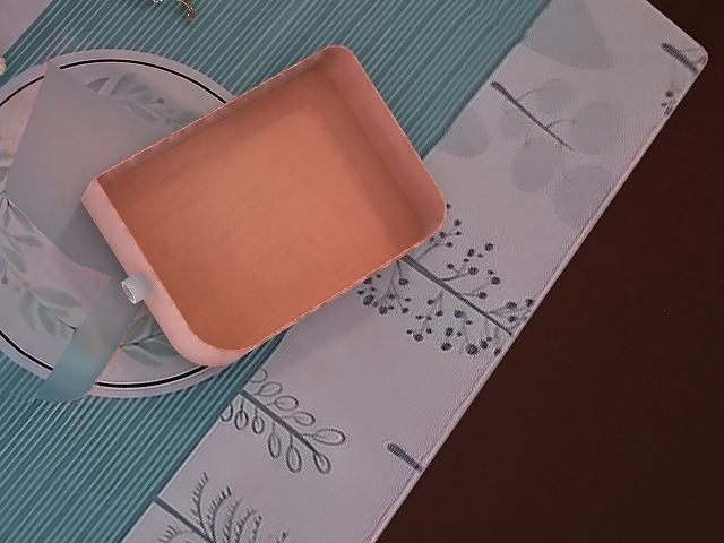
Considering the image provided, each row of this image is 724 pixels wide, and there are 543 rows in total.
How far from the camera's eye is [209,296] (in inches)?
46.91

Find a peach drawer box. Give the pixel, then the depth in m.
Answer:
(277,192), 1.218 m

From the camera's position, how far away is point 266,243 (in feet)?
3.967

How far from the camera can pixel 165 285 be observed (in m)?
1.185

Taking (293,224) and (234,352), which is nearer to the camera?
(234,352)

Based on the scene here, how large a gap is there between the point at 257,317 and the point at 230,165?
0.318ft

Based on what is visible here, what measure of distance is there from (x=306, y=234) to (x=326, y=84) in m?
0.100

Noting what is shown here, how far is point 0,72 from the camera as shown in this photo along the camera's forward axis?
1.182 m

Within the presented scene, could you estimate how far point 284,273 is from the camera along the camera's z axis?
3.965 ft

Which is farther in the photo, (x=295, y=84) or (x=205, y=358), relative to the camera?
(x=295, y=84)

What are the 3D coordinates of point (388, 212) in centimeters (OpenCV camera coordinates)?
(1.7, -3.8, 123.7)

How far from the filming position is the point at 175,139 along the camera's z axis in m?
1.177

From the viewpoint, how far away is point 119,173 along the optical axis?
3.840 ft

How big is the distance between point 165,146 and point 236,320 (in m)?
0.115

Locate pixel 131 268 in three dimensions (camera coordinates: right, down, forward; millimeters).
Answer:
(-138, -2, 1166)

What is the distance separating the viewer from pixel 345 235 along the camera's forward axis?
1225 millimetres
